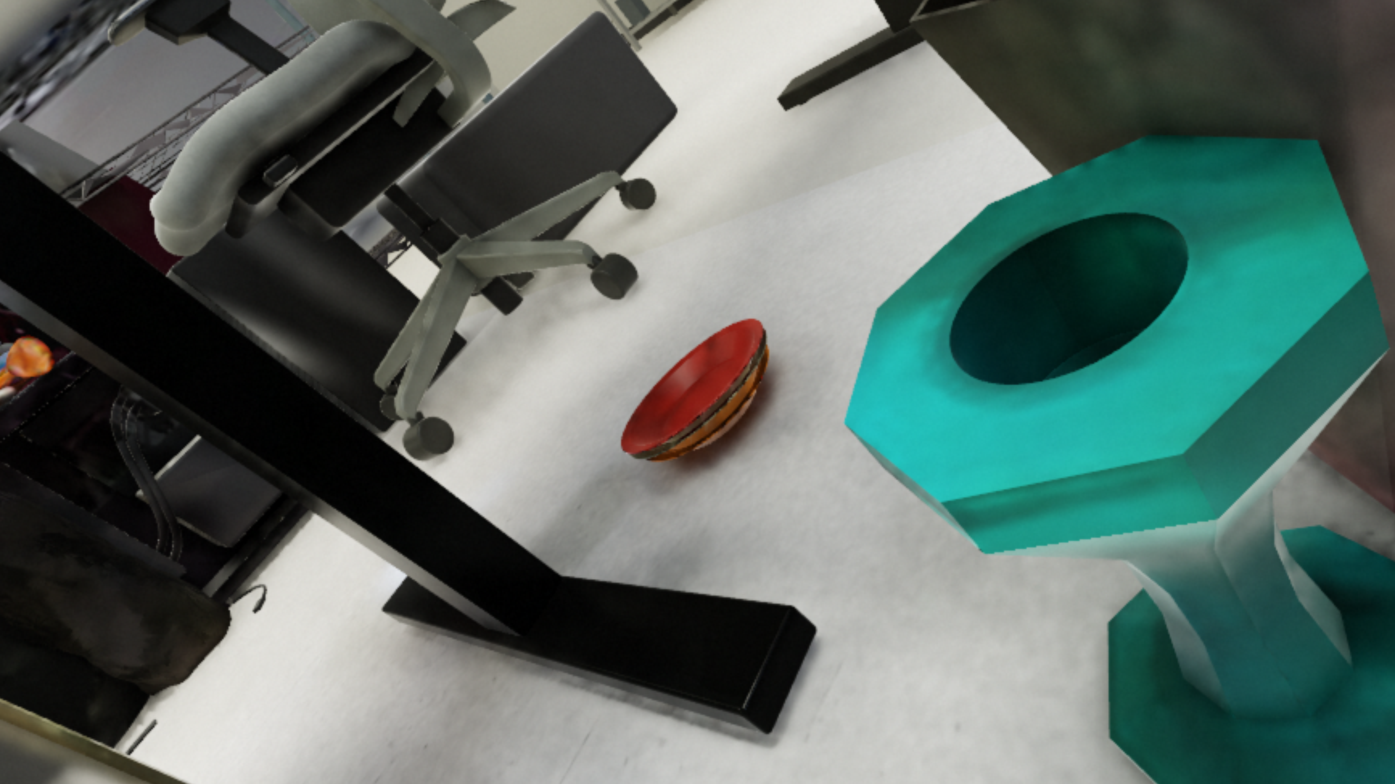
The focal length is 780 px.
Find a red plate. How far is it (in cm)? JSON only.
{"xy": [671, 404], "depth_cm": 78.4}
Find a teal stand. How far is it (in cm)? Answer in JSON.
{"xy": [1193, 358], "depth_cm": 16.3}
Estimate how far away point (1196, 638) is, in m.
0.267
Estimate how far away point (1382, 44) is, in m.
0.162
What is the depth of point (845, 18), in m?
1.664
